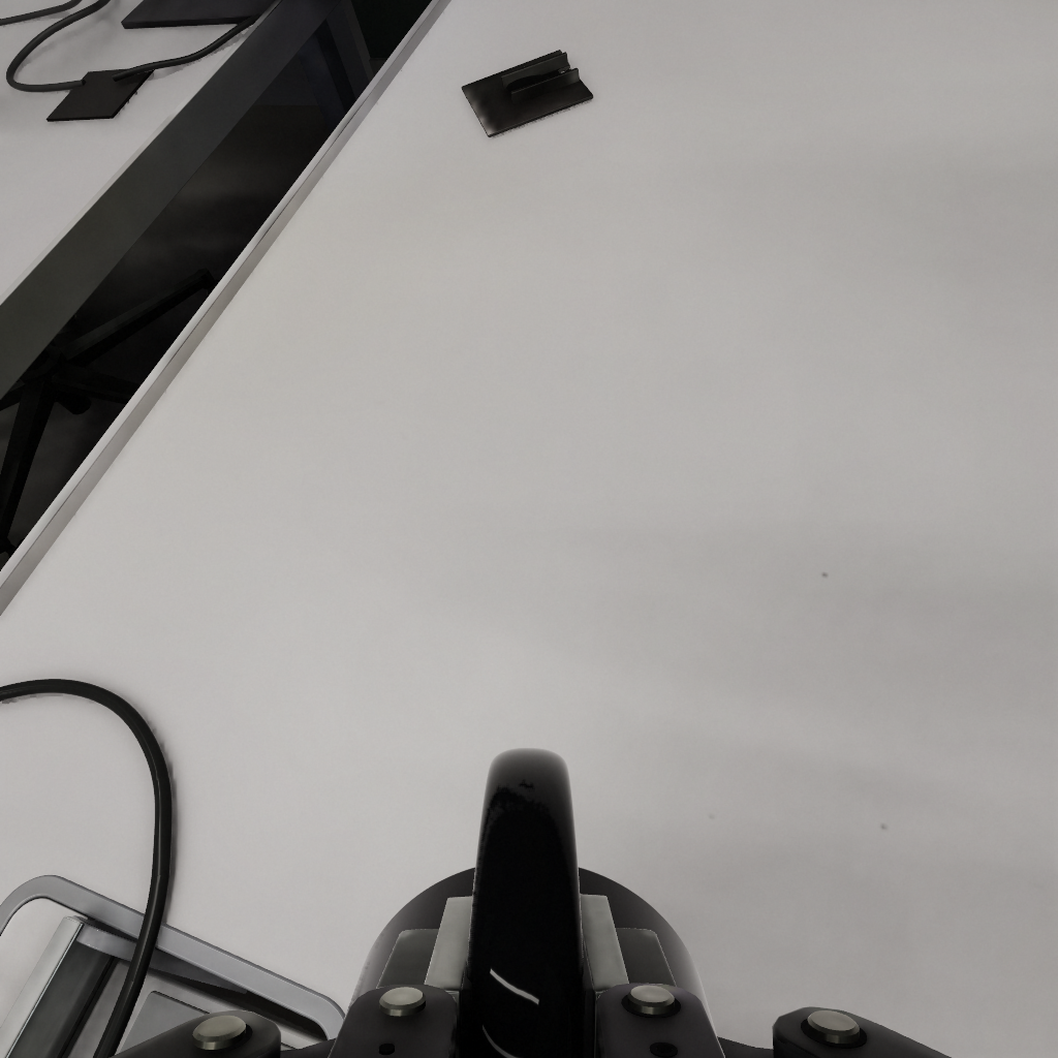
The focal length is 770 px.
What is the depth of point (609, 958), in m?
0.102
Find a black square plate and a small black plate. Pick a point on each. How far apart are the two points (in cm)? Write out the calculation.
Black square plate: at (96, 103), depth: about 66.3 cm
Small black plate: at (496, 105), depth: about 54.3 cm
Gap in the image plane: about 35.4 cm
Depth gap = 66.3 - 54.3 = 12.0 cm
Distance = sqrt(gap in the image plane^2 + depth gap^2) = sqrt(35.4^2 + 12.0^2) = 37.4 cm
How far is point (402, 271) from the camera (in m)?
0.467
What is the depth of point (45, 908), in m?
0.294
